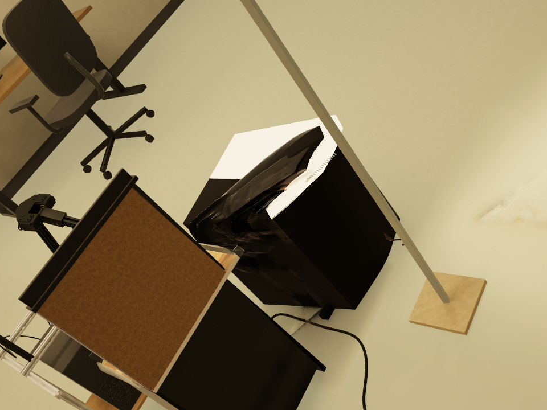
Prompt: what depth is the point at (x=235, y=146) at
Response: approximately 199 centimetres

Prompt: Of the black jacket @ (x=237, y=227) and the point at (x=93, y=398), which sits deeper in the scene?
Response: the point at (x=93, y=398)

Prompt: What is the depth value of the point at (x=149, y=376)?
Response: approximately 132 centimetres

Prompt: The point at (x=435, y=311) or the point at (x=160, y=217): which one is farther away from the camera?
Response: the point at (x=435, y=311)

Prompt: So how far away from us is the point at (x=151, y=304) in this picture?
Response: approximately 131 centimetres

